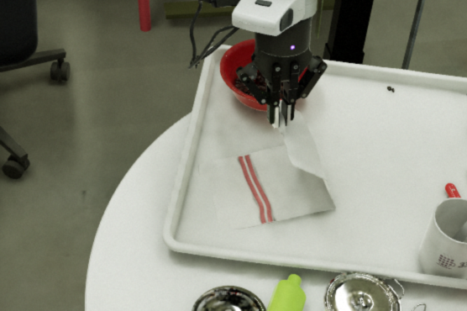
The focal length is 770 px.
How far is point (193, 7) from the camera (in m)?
2.580
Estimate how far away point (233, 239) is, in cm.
111.3
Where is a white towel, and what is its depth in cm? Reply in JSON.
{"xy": [284, 192], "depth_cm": 117.8}
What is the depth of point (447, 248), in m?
1.041
